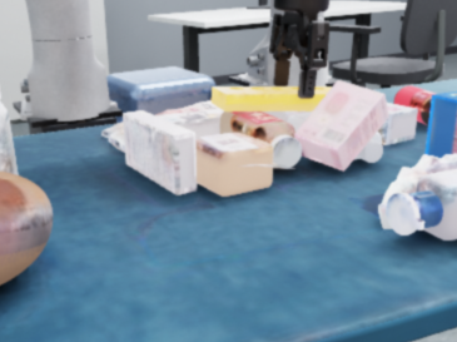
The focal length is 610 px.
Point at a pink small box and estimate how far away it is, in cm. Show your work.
Pixel: (352, 109)
Edge pixels: (313, 160), (370, 90)
Size in the image = sqrt((370 - 313)^2 + (160 - 90)^2) = 90 px
True size: about 11.2 cm
Distance = focal length * true size / size in the image = 610 * 11.2 / 90 = 75.9 cm
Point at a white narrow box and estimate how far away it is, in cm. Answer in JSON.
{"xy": [162, 155], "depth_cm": 74.5}
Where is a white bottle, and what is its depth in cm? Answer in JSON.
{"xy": [440, 196], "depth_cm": 57.0}
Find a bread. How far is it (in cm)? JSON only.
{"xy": [237, 158], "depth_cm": 70.5}
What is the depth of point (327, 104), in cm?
79.0
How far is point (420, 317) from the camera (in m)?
0.47
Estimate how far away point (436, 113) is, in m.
0.77
